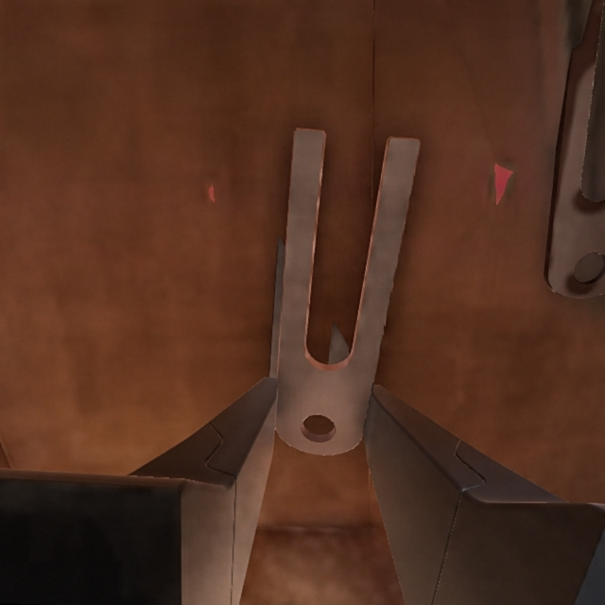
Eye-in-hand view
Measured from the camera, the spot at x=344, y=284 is 11 centimeters away.
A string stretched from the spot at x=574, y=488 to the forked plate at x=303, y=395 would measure 13 centimeters.
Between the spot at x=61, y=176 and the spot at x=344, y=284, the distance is 9 centimeters.
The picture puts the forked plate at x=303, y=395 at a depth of 10 centimeters.
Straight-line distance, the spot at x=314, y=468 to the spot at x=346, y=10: 15 centimeters.
